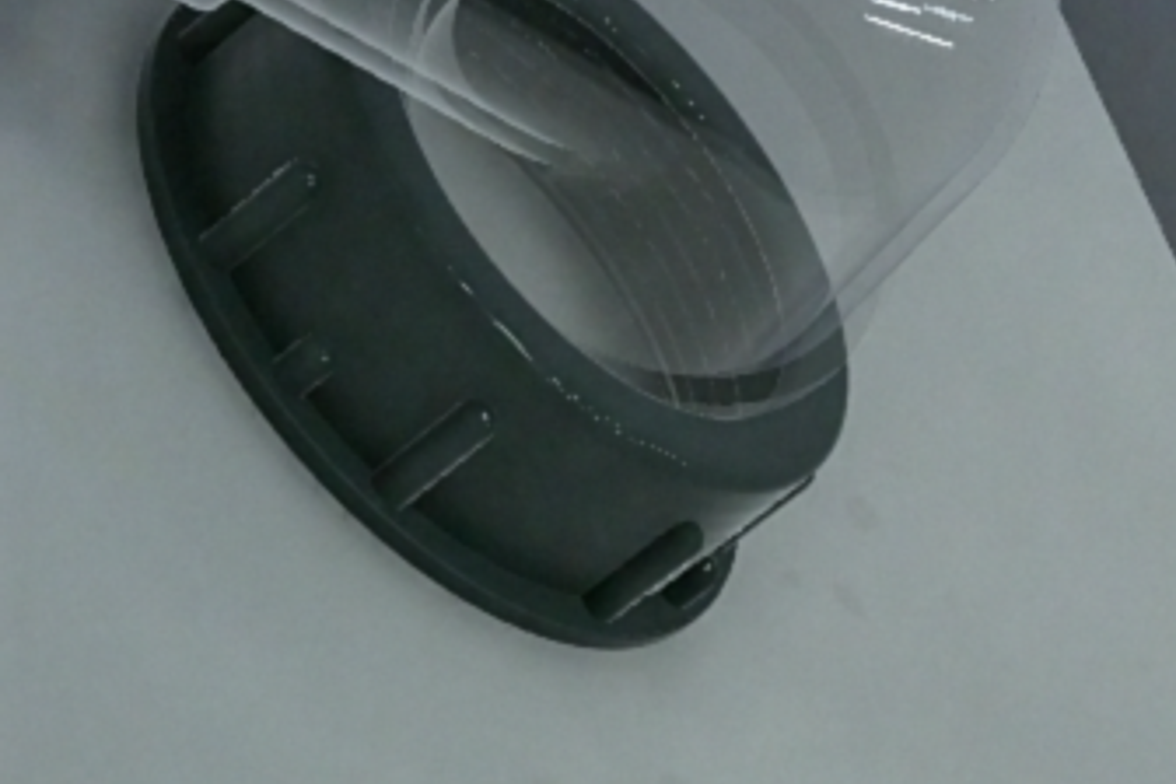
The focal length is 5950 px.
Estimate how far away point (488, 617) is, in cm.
49.6
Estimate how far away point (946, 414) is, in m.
0.580
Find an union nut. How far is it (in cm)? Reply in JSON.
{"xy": [372, 369], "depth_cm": 48.6}
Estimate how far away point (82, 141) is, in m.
0.490
